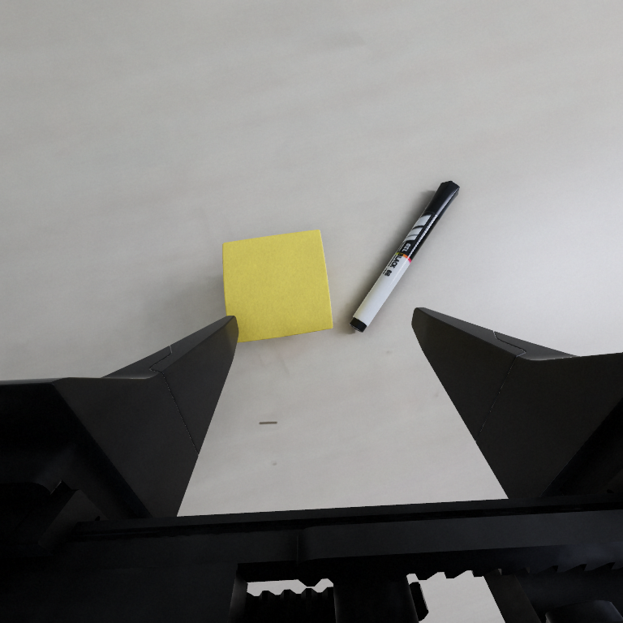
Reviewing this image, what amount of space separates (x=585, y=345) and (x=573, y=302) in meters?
0.04

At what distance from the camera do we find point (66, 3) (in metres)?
0.20

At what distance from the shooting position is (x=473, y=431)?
0.08 metres

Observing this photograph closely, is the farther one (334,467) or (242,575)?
(334,467)

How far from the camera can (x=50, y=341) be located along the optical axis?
18.6 centimetres

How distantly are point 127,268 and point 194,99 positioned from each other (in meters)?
0.16

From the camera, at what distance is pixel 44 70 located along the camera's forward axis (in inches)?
7.83

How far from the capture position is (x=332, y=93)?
0.20 metres

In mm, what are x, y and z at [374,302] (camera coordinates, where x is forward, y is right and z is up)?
(179, 49, 7)

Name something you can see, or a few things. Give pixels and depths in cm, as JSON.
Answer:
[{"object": "yellow cube", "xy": [277, 291], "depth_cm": 13.4}]

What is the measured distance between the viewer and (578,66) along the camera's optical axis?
0.21m

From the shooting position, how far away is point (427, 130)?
0.668ft

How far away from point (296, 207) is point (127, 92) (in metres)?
0.18

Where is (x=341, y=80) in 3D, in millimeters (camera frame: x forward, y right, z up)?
(204, 27, 206)

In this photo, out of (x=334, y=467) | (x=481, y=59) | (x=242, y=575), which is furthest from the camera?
(x=481, y=59)

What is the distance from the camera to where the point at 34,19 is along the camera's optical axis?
0.20 m

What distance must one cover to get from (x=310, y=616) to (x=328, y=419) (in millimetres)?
153
